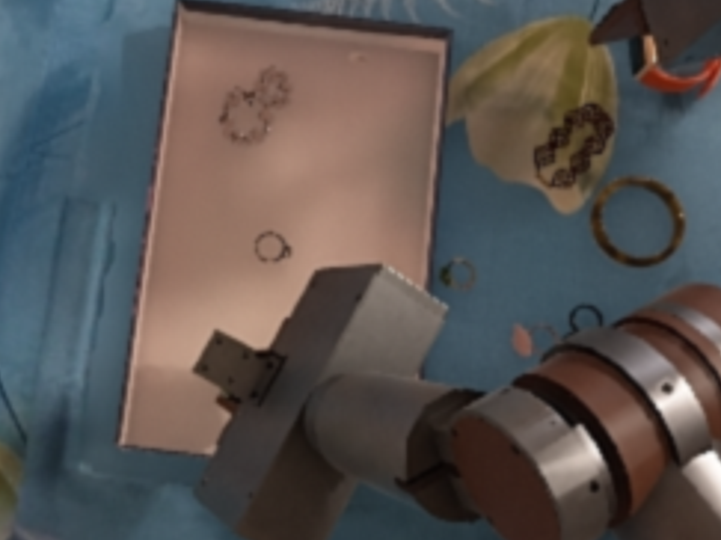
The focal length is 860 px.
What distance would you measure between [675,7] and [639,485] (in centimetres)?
25.2

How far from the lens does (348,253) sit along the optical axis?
1.947ft

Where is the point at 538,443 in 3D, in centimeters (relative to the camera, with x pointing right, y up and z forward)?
(5.1, -5.1, 25.4)

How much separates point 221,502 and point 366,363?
9.9 cm

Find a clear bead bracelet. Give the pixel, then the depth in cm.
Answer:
(226, 117), 59.2 cm

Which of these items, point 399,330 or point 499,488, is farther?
point 399,330

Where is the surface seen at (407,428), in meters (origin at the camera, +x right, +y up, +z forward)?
(0.016, -0.056, 0.303)

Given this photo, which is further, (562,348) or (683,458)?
(562,348)

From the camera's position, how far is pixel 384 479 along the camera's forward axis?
319 millimetres

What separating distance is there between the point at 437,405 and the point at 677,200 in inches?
14.95

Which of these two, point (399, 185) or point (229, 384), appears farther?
point (399, 185)

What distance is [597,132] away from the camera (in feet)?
2.089

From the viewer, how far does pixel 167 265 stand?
575 millimetres

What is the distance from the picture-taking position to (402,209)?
606 mm

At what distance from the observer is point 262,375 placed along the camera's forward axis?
0.457m

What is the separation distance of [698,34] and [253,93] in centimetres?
29.5

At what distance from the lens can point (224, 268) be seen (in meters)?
0.580

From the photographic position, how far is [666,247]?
0.619 metres
